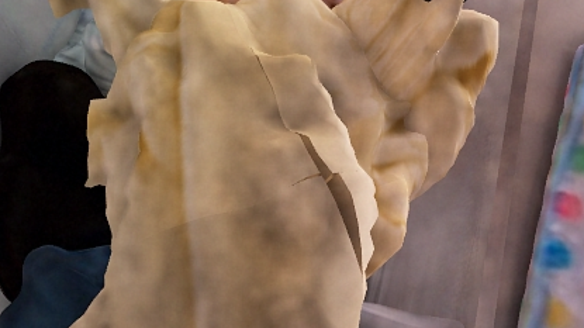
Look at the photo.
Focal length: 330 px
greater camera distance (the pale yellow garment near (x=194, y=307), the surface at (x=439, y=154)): the surface at (x=439, y=154)
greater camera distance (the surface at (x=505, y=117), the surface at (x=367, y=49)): the surface at (x=505, y=117)
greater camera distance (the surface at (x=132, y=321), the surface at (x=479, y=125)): the surface at (x=479, y=125)
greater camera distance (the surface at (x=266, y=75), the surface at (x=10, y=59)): the surface at (x=10, y=59)
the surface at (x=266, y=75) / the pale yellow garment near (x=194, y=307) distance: 6.8 cm
